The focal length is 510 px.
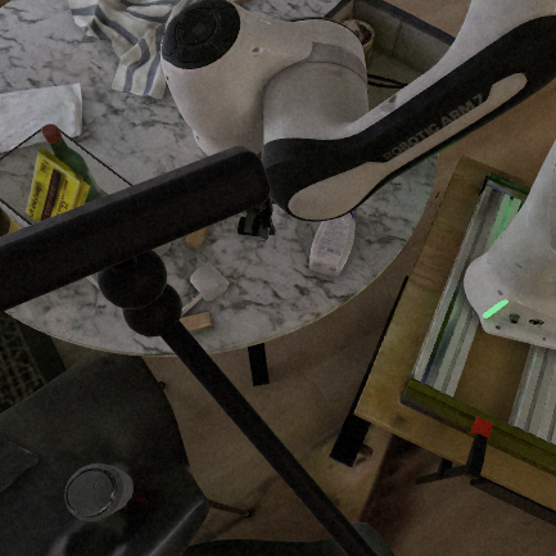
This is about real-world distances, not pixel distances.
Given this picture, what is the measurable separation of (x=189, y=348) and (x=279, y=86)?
23.5 centimetres

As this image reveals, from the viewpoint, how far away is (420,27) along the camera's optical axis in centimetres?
105.1

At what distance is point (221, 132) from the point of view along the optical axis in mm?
473

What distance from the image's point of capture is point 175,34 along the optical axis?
420mm

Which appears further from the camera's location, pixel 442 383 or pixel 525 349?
pixel 525 349

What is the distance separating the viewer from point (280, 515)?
143.5cm

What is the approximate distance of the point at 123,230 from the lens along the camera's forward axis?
0.258 m

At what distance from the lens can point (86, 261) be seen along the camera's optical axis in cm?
25.9

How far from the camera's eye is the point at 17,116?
41.98 inches

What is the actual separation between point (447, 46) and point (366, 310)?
0.878 meters

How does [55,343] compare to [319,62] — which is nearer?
[319,62]

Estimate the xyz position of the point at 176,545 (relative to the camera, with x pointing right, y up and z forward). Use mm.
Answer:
(-137, -366, 717)

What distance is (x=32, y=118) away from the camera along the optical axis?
41.84 inches

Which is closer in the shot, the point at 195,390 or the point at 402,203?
the point at 402,203

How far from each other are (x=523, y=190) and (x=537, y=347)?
328 mm

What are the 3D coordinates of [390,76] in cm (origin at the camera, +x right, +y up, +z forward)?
(25.4, 45.2, 112.4)

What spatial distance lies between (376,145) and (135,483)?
918mm
